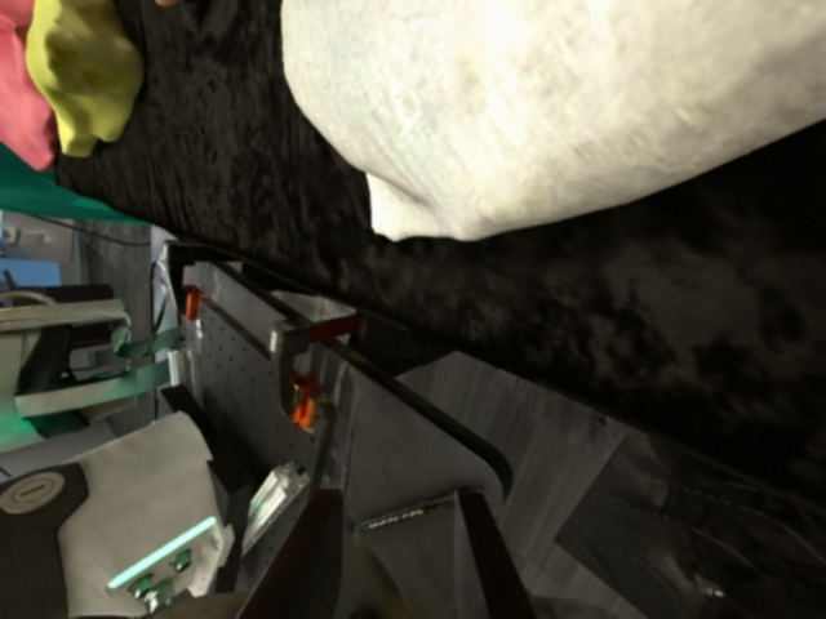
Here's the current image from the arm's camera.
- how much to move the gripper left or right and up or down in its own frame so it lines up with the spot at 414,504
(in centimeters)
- Right: 0.5cm, down: 7.4cm
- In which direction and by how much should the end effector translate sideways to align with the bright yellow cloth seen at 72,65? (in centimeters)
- Left: 23.1cm
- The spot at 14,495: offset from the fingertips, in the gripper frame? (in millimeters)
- Left: 295mm, down: 72mm, forward: 177mm
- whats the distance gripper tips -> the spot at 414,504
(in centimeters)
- 18.3cm
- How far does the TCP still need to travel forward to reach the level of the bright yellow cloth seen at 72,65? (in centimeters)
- 12.6cm
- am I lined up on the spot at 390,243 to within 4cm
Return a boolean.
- False
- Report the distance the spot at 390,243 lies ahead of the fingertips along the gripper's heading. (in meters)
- 0.048m
